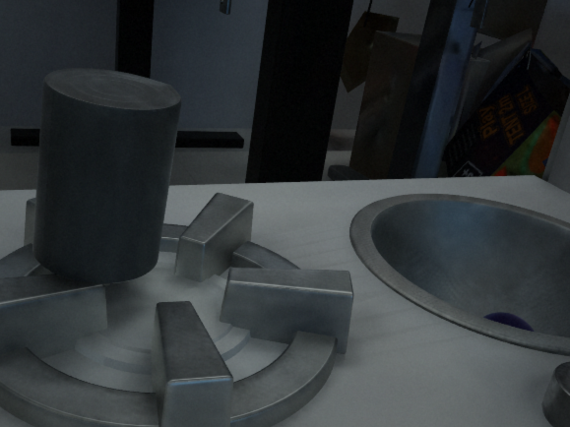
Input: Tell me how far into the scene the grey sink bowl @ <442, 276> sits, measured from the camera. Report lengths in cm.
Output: It's roughly 39.9 cm from the lens.
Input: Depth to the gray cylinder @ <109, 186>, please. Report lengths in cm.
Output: Around 20.2 cm.
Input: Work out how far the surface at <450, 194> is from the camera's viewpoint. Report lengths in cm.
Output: 41.4 cm from the camera.
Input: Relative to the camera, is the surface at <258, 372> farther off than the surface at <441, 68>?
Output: no
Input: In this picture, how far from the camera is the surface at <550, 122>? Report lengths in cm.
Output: Roughly 123.7 cm.
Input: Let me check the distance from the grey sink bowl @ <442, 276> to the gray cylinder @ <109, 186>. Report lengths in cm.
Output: The distance is about 25.2 cm.
